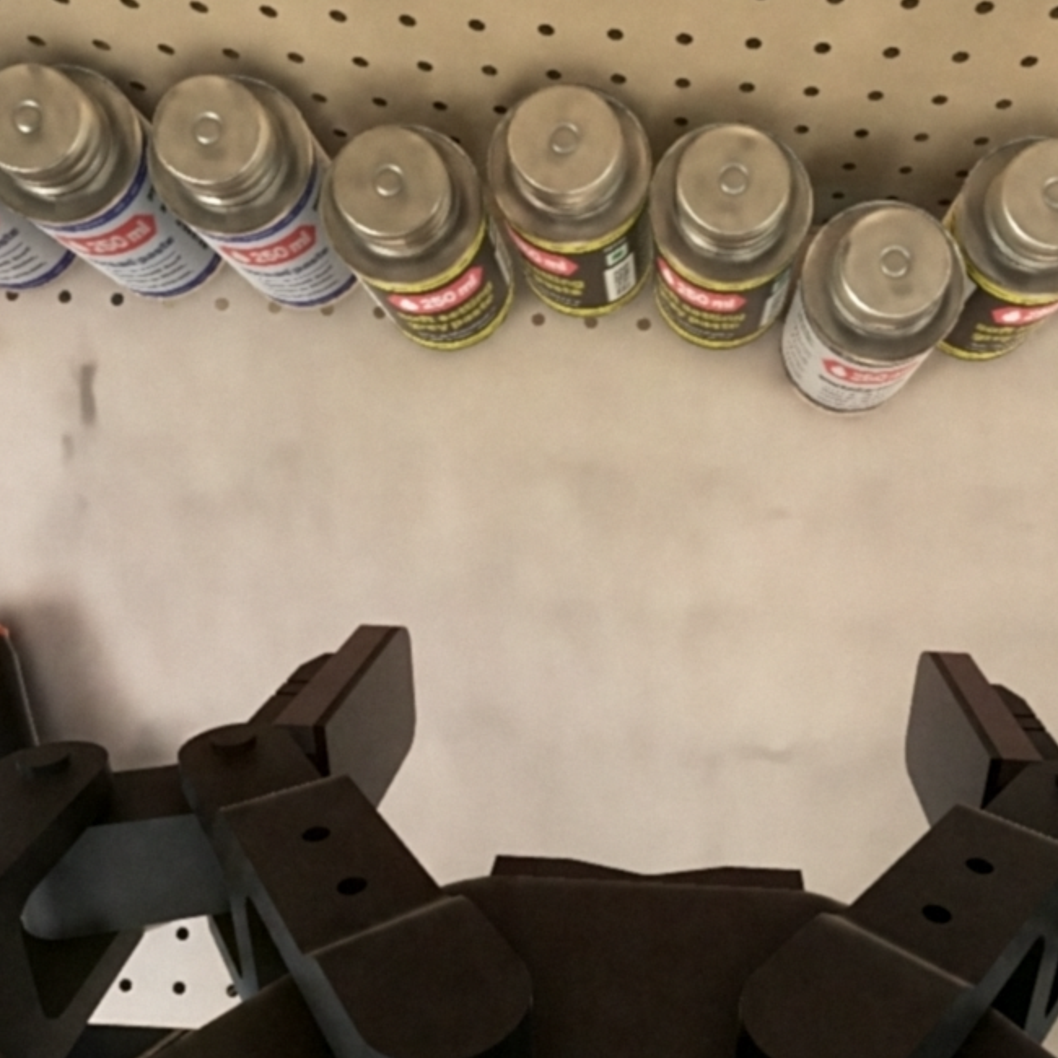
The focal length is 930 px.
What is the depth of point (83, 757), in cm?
10.5
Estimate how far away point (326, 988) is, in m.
0.066
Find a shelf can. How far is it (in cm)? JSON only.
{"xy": [417, 230], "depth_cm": 35.6}
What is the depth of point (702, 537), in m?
0.448
